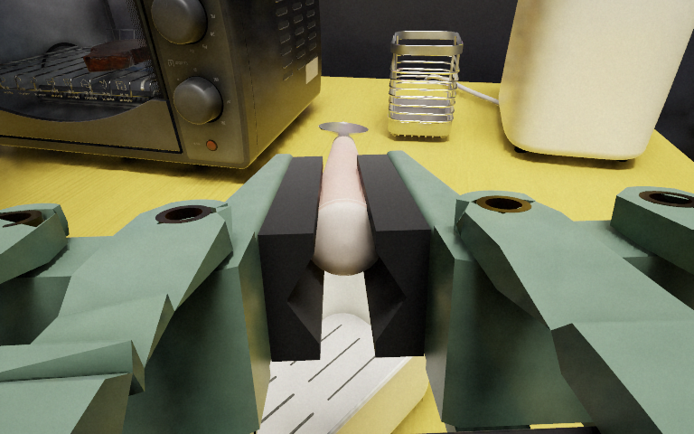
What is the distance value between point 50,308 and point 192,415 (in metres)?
0.020

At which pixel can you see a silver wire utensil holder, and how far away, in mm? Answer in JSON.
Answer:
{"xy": [437, 108], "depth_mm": 529}

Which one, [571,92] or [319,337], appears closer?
[319,337]

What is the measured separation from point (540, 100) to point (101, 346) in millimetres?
422

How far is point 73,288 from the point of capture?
3.2 centimetres

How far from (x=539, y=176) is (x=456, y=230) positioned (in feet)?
1.245

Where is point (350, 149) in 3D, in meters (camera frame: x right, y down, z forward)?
(0.001, -0.022, 0.130)

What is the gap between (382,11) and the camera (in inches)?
30.79

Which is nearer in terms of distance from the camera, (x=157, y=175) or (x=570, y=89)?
(x=570, y=89)

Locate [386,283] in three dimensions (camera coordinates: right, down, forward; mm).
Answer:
(7, 11, 68)

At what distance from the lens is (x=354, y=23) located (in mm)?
804

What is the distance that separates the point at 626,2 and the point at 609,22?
0.017 meters

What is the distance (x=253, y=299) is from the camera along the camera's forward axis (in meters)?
0.050

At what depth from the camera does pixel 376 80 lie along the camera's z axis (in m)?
0.697

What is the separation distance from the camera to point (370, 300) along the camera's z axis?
71 mm

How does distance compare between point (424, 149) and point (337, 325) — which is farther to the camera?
point (424, 149)

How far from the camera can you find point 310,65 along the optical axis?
0.482 m

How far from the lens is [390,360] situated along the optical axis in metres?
0.200
